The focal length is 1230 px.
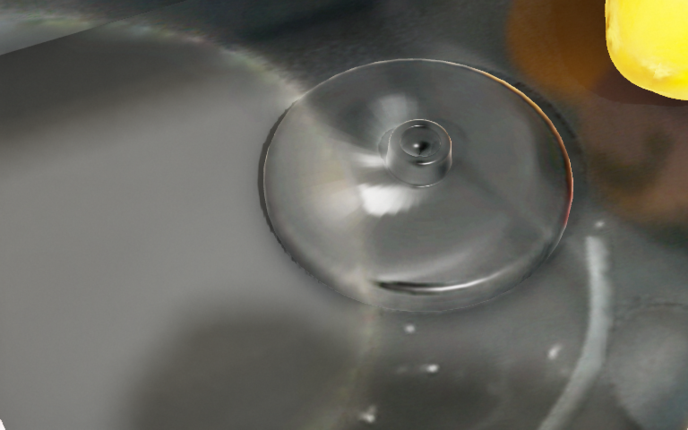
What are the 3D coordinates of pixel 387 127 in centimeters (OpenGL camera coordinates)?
(2.0, 4.1, -57.9)

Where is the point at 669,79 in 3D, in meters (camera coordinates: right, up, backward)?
(0.150, 0.063, -0.566)

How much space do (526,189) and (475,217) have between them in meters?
0.029

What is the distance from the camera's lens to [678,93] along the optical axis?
0.582 metres

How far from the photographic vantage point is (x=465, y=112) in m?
0.586

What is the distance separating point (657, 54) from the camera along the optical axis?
1.838 ft

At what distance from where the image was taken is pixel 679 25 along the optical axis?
1.813 ft

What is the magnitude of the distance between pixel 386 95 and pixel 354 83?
1.8 centimetres

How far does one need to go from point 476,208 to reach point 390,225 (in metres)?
0.040

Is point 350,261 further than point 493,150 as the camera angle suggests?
No

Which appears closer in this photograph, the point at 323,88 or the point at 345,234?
the point at 345,234

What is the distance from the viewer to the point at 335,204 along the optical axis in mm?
552

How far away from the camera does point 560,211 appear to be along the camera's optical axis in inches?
21.73

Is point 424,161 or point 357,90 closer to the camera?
point 424,161

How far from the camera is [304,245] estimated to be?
541 mm

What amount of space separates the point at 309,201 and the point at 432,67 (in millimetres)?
103

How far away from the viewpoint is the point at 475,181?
55.9 centimetres

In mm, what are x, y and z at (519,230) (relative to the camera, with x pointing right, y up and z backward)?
(78, -7, -544)

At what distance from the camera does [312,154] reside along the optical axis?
1.870ft

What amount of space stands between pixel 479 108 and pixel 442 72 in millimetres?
30

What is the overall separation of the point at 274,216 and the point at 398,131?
68 millimetres
